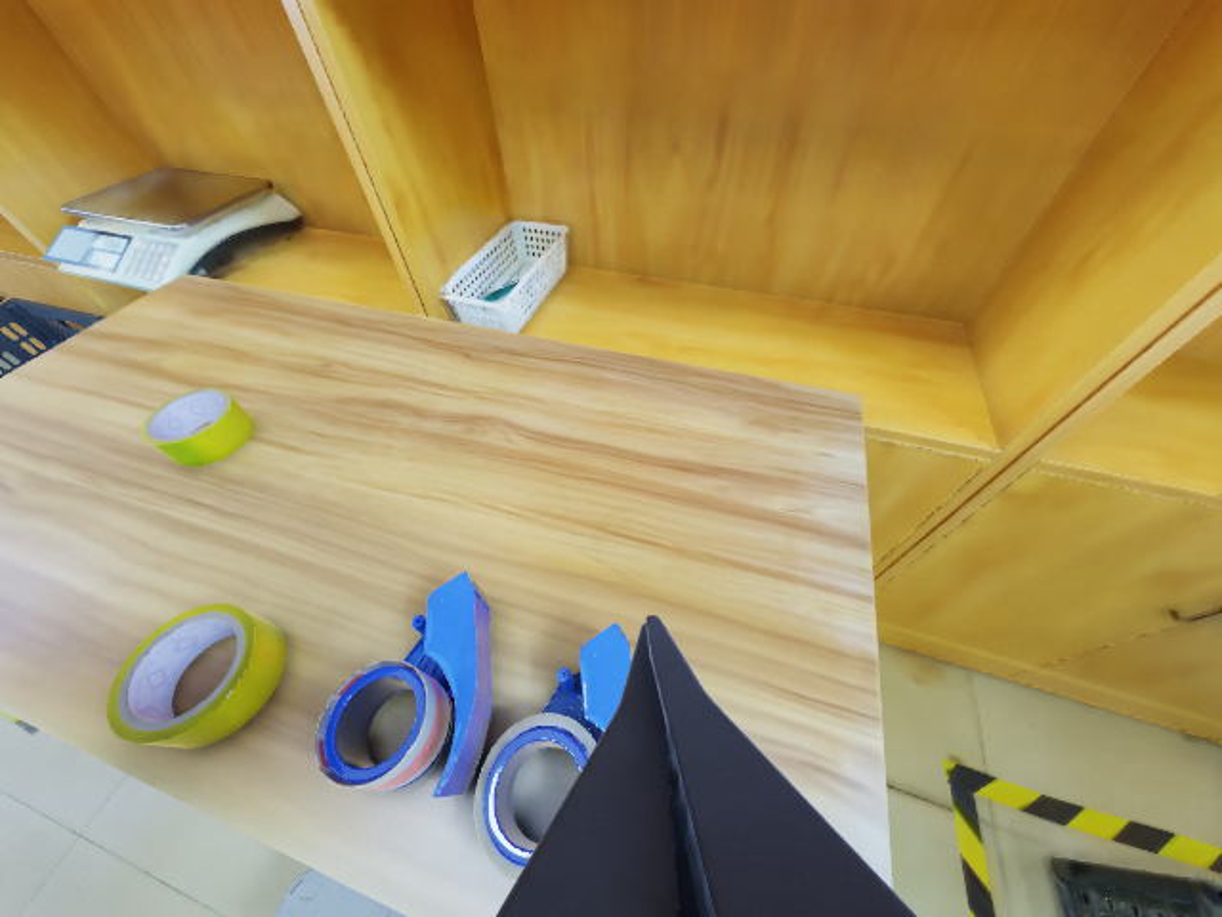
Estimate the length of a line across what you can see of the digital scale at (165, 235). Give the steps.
True size ~ 45.0 cm
Edges: (59, 268), (272, 188)
Size in the image = sqrt((272 - 59)**2 + (268 - 188)**2) = 228 px
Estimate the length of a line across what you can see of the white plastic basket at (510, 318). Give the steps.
True size ~ 14.3 cm
Edges: (483, 246), (540, 303)
Size in the image = sqrt((540 - 483)**2 + (303 - 246)**2) = 81 px
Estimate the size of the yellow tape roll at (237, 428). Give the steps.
True size ~ 10.3 cm
Edges: (170, 399), (227, 456)
Size in the image = sqrt((227 - 170)**2 + (456 - 399)**2) = 81 px
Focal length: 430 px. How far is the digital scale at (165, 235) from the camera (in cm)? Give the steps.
Distance = focal length * true size / size in the image = 430 * 45.0 / 228 = 84.9 cm
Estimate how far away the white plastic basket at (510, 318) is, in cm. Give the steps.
Distance = focal length * true size / size in the image = 430 * 14.3 / 81 = 75.9 cm
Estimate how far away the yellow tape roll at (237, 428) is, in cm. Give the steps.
Distance = focal length * true size / size in the image = 430 * 10.3 / 81 = 54.7 cm
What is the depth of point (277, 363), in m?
0.637
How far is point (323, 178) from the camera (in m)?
0.909
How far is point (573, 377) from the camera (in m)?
0.603
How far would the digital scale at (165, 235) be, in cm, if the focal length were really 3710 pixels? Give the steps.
Distance = focal length * true size / size in the image = 3710 * 45.0 / 228 = 732.2 cm
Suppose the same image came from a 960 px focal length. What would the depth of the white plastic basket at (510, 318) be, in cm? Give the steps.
Distance = focal length * true size / size in the image = 960 * 14.3 / 81 = 169.5 cm
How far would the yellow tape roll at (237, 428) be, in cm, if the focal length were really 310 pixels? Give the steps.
Distance = focal length * true size / size in the image = 310 * 10.3 / 81 = 39.4 cm
